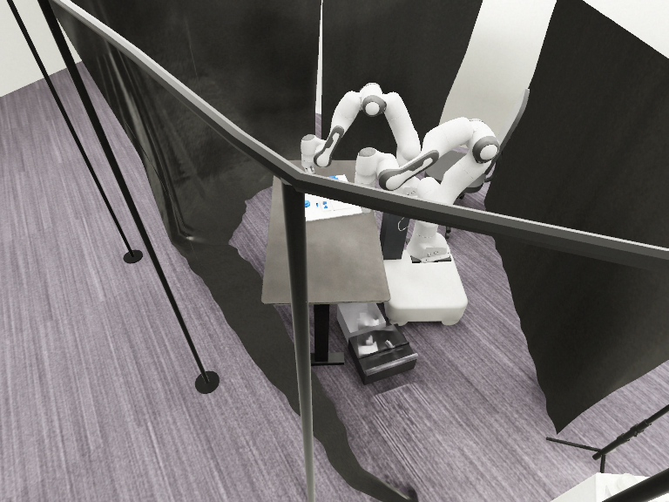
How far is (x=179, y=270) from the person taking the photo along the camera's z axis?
2903 mm

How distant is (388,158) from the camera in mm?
1629

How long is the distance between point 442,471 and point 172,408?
148.5cm

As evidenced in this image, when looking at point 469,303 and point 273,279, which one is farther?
point 469,303

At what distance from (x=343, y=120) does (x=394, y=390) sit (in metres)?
1.54

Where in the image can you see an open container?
[395,355]

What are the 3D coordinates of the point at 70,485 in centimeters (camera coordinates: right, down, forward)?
(-127.9, 113.5, 191.0)

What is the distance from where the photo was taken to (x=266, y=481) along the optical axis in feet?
6.37

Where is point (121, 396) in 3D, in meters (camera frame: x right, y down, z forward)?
(-1.205, 0.821, 2.226)

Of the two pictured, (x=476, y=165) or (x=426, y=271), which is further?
(x=426, y=271)

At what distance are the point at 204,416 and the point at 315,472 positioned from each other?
2.230 ft

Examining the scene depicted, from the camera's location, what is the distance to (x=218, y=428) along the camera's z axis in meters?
2.12

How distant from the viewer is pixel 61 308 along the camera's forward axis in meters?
2.63

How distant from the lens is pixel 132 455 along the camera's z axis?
2.01 meters

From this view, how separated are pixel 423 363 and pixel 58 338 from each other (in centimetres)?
228.9

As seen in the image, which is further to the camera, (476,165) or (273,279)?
(273,279)

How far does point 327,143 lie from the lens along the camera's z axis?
2.08m

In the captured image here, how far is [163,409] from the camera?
2.18 m
